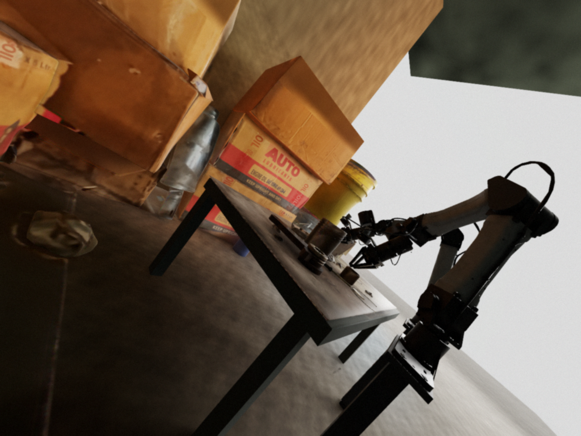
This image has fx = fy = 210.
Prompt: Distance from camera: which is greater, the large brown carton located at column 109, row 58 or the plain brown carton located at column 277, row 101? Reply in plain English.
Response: Of the pair the large brown carton located at column 109, row 58 and the plain brown carton located at column 277, row 101, the one farther out is the plain brown carton.

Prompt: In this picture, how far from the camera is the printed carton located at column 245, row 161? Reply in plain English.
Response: The camera depth at the printed carton located at column 245, row 161 is 124.1 cm.

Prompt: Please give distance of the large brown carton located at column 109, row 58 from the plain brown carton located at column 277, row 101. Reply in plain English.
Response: Measured in 3D, the distance from the large brown carton located at column 109, row 58 to the plain brown carton located at column 277, row 101 is 63.6 cm.

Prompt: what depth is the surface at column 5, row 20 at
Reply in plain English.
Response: As far as I can tell, the surface at column 5, row 20 is 54.0 cm from the camera.

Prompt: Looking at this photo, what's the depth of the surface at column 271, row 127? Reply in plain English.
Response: As far as I can tell, the surface at column 271, row 127 is 109.5 cm from the camera.

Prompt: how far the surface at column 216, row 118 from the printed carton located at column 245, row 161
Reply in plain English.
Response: The surface at column 216, row 118 and the printed carton located at column 245, row 161 are 27.5 cm apart.

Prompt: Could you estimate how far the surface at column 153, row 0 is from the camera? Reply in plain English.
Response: The range from the camera to the surface at column 153, row 0 is 69.6 cm.

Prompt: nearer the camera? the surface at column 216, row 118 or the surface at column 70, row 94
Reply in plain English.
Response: In the comparison between the surface at column 216, row 118 and the surface at column 70, row 94, the closer to the camera is the surface at column 70, row 94.

